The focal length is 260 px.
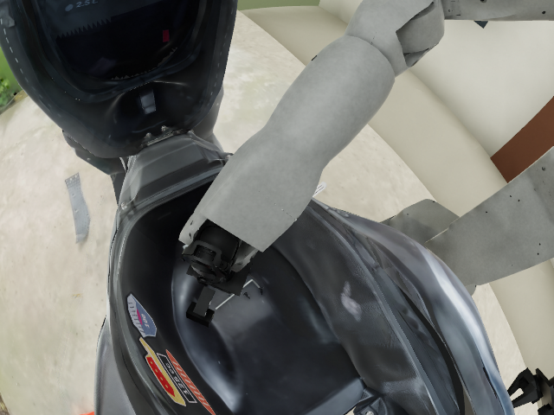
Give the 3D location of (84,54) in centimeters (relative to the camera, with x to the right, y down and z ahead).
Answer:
(-28.5, -22.6, 25.3)

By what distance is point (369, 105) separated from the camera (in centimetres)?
25.8

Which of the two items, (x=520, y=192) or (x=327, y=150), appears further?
(x=520, y=192)

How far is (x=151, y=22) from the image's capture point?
0.276m

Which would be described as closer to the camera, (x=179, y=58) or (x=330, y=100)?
(x=330, y=100)

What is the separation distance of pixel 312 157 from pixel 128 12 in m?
0.332

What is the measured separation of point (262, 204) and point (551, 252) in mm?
553

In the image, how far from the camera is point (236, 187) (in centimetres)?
26.0

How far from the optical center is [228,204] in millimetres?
267

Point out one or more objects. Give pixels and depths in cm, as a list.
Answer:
- grey perforated strap (82,212): 110.4 cm

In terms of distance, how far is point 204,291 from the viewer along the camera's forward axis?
1.296ft

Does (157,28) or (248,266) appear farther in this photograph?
(248,266)

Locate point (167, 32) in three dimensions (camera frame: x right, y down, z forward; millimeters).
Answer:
(-172, -275, 308)

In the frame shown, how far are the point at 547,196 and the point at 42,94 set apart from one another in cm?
88.4

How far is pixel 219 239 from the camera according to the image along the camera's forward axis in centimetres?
30.5

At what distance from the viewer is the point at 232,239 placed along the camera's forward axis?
12.45 inches

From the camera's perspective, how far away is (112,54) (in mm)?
282

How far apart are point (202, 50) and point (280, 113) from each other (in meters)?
0.285
